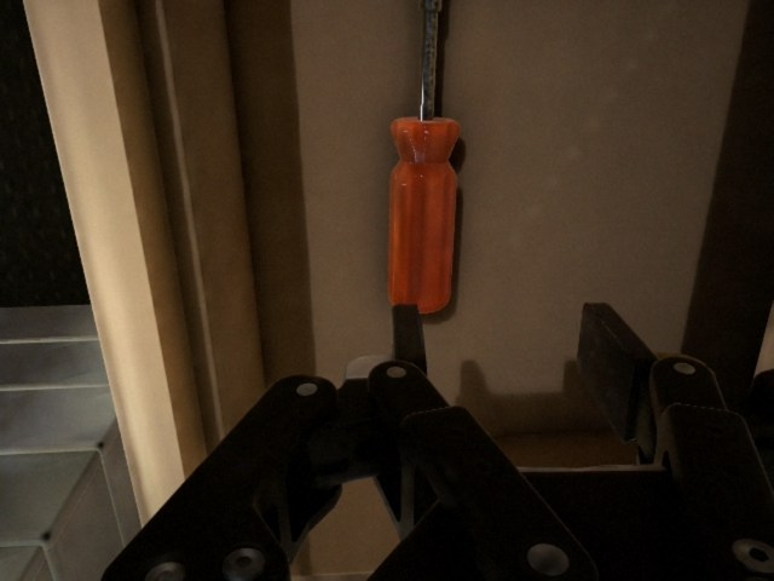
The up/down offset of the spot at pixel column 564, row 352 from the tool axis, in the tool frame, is 7.7 centimetres down.
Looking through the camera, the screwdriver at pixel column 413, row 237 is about 26.5 centimetres away.
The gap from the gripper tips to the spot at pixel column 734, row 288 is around 21.0 centimetres.
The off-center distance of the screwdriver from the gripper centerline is 2.1 centimetres left.
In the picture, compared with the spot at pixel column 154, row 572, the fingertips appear higher.
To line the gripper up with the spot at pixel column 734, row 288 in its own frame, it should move 15.3 centimetres right and 4.1 centimetres down.
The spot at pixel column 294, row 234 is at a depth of 29.0 centimetres.
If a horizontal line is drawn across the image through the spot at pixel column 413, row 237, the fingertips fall below it.
